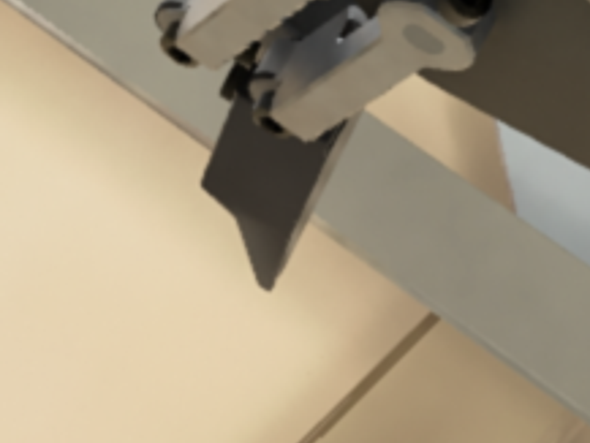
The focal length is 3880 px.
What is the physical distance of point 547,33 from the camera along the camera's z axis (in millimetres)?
395

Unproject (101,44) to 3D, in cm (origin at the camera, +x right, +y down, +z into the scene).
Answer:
(-3.1, -2.8, 62.1)

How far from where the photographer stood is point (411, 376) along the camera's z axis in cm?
60.5

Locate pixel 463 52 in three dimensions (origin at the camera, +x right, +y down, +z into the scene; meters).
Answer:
(0.017, -0.017, 0.393)

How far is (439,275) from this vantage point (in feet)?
1.987

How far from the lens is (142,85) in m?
0.619

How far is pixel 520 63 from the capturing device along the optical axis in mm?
402

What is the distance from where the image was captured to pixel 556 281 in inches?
23.80

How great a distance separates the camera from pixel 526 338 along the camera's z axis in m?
0.602

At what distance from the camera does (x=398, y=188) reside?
0.611 m

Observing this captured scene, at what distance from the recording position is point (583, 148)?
1.348 ft
